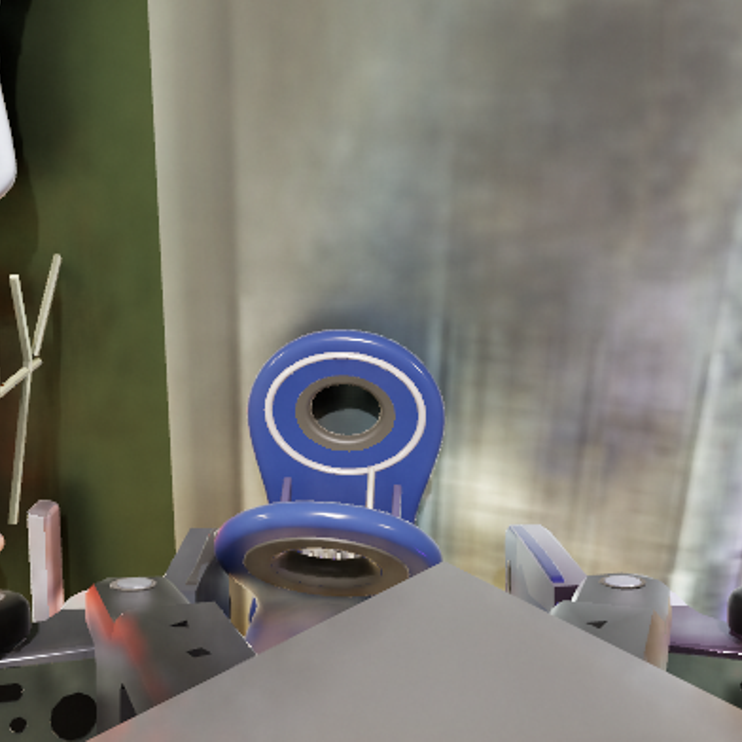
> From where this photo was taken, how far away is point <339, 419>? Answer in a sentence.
Point <339, 419> has a depth from the camera of 7.8 inches.
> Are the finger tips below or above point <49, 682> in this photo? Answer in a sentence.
The finger tips appear above point <49, 682> in the photo.
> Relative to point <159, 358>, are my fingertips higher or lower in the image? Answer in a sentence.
In the image, the fingertips appear lower than point <159, 358>.
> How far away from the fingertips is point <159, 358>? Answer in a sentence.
The separation between the fingertips and point <159, 358> measures 2.2 inches.
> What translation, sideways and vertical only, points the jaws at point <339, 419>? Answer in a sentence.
For the TCP to aim directly at point <339, 419>, the required in-plane correction is 0.2 inches left and 1.1 inches up.
